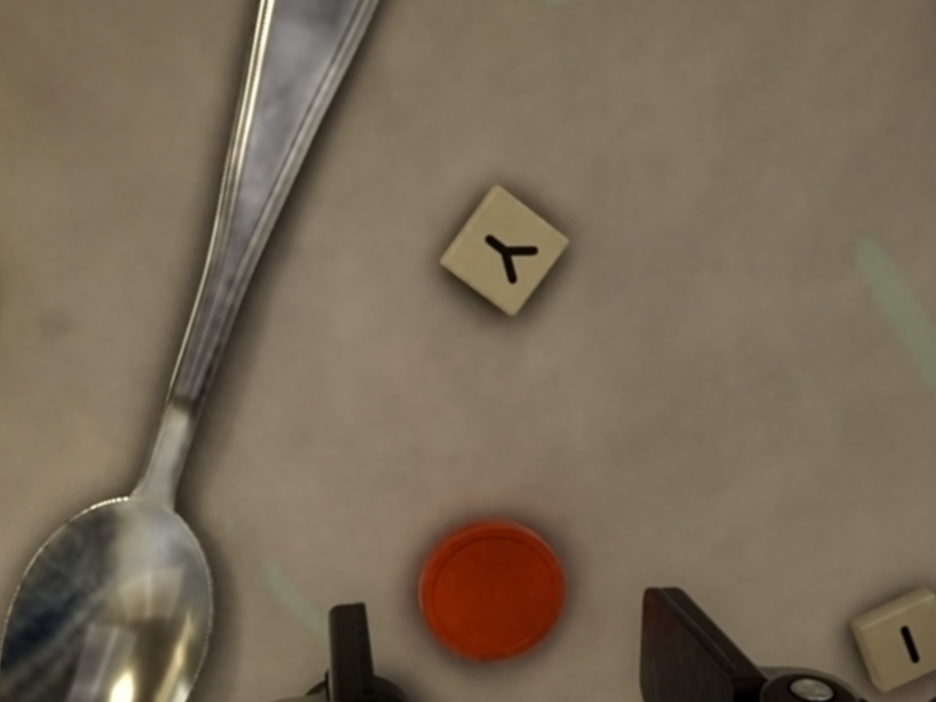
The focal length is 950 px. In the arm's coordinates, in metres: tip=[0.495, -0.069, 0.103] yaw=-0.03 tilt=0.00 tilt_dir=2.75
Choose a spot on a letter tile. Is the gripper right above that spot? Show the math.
Letter tile: pixel (916, 641)
Spot straight below the gripper: (466, 552)
Offset right in the image: about 0.106 m
Offset up in the image: about -0.028 m
Image right, in the arm's axes = (cos(yaw), sin(yaw)) = (cos(-0.03), sin(-0.03)) = (1.000, -0.030)
Image up, in the arm's axes = (-sin(yaw), cos(yaw)) = (0.030, 1.000)
Move = offset right * image right + offset up * image up = 0.106 * (1.000, -0.030) + (-0.028) * (0.030, 1.000) = (0.105, -0.031) m
Goal = tip + move = (0.495, -0.069) + (0.105, -0.031) = (0.600, -0.100) m
Length of the move = sqrt(0.105^2 + (-0.031)^2) = 0.109 m
Lined up (within 0.02 m)? 0.109 >= 0.02, so no
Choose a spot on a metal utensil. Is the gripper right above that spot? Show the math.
Metal utensil: pixel (63, 674)
Spot straight below the gripper: (466, 552)
Offset right in the image: about -0.091 m
Offset up in the image: about -0.024 m
Image right, in the arm's axes = (cos(yaw), sin(yaw)) = (cos(-0.03), sin(-0.03)) = (1.000, -0.030)
Image up, in the arm's axes = (-sin(yaw), cos(yaw)) = (0.030, 1.000)
Move = offset right * image right + offset up * image up = -0.091 * (1.000, -0.030) + (-0.024) * (0.030, 1.000) = (-0.092, -0.021) m
Goal = tip + move = (0.495, -0.069) + (-0.092, -0.021) = (0.403, -0.090) m
Length of the move = sqrt((-0.092)^2 + (-0.021)^2) = 0.094 m
Lined up (within 0.02 m)? 0.094 >= 0.02, so no
